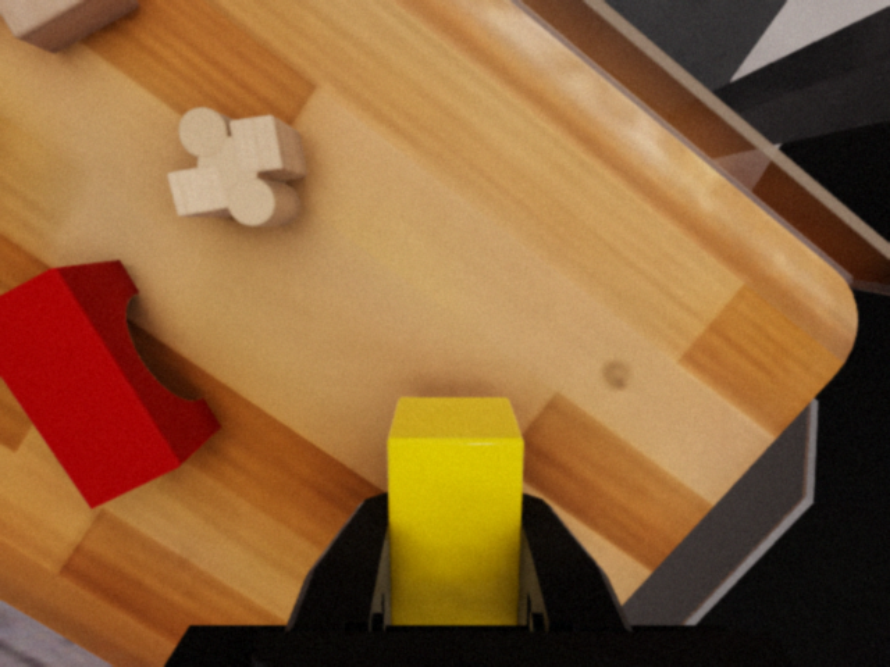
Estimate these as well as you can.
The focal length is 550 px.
Prompt: Sighting down the gripper, is the transparent guard panel near (x=647, y=43) within 2 inches of that line? (yes/no)
Response: No.

Prompt: How far do I shift left or right to line up with the pale wooden block near (x=264, y=149) (inches)?
Response: left by 1.8

Prompt: For the gripper to line up with the pale wooden block near (x=264, y=149), what vertical move in the gripper's own frame is needed (inches)?
Response: up by 3.8

Prompt: How far ahead, along the approach direction, is the pale wooden block near (x=264, y=149) from the gripper fingers (inches)?
Response: 0.4

Prompt: Tool tip moves 0.8 inches along its heading. Still short of the transparent guard panel near (x=647, y=43) afterwards? (yes/no)
Response: No.

